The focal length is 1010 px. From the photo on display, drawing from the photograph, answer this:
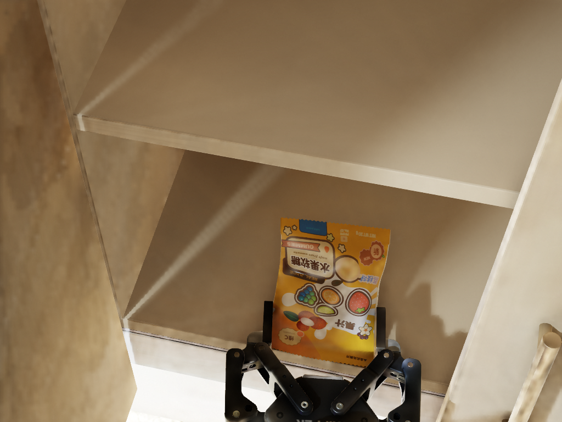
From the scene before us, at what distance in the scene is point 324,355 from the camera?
0.80 m

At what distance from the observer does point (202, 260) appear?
34.02 inches

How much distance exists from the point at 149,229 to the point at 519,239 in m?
0.37

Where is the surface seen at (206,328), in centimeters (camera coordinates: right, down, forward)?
(-6.1, 9.6, 82.4)

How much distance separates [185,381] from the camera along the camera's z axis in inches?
55.72

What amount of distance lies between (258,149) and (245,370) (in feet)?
0.73

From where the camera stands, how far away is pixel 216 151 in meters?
0.63

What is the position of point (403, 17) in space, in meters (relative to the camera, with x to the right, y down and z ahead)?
(0.082, -0.130, 0.680)

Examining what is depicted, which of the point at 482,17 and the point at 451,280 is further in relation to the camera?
the point at 451,280

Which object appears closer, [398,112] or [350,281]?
[398,112]

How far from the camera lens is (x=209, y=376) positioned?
87.5 cm

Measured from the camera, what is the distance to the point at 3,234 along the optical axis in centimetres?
52.5

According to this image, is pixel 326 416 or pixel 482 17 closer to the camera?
pixel 482 17

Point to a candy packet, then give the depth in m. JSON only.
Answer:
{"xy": [310, 306], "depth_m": 0.796}

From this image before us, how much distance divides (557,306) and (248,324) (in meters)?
0.28

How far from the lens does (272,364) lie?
29.76 inches

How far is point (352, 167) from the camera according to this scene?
0.61 metres

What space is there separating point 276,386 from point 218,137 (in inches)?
9.07
